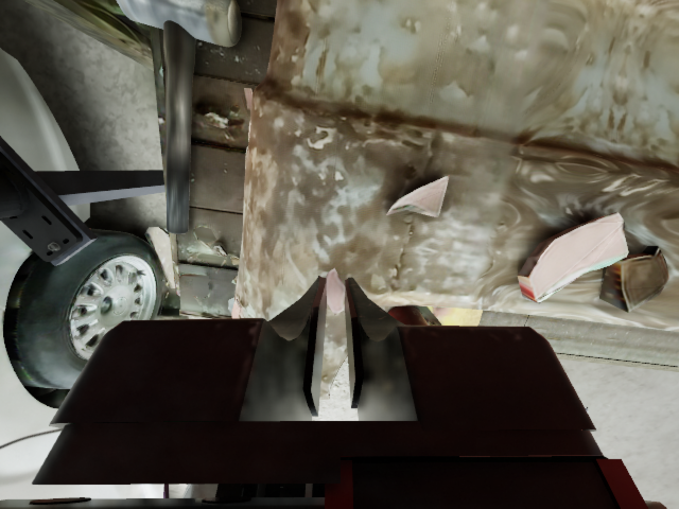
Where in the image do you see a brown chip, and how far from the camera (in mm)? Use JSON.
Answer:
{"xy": [627, 277], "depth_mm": 184}

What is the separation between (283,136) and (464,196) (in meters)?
0.12

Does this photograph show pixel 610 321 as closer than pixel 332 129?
No

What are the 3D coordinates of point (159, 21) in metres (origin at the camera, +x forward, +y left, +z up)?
(0.283, 0.200, 0.259)

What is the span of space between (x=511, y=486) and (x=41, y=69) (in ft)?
5.37

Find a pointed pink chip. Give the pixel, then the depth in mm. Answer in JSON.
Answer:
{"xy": [416, 203], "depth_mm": 160}

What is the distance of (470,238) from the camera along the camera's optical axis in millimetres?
179

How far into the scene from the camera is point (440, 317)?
0.45 m

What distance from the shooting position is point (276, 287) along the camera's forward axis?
19.7 centimetres

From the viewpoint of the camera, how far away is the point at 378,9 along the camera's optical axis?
0.15 m

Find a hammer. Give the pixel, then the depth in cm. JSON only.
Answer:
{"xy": [167, 15], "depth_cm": 27.5}

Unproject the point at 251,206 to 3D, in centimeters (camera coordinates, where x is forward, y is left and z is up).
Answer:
(19.4, 6.7, 3.7)

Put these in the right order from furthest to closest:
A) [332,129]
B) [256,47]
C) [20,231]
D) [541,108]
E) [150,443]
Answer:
[20,231], [256,47], [541,108], [332,129], [150,443]

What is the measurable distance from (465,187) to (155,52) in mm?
433

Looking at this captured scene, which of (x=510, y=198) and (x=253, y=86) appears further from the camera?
(x=253, y=86)

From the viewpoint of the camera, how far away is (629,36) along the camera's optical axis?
0.579 feet

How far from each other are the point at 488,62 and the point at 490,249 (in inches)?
4.98

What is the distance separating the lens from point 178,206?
357 millimetres

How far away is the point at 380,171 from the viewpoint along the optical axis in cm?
16.4

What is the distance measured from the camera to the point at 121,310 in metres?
1.01
